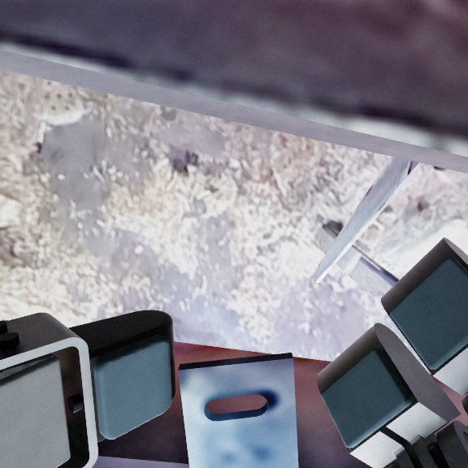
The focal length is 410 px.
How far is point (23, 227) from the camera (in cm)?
85.6
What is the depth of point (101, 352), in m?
0.095
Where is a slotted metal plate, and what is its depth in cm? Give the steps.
Position in the image: (239, 435)
Edges: (183, 415), (295, 410)
Size in pixels = sqrt((295 - 183)^2 + (415 - 410)^2) = 112 px
Actual size: about 2.9 cm
Distance = focal length * actual size / size in pixels = 410 * 2.9 / 112 = 10.6 cm
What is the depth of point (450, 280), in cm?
9.9
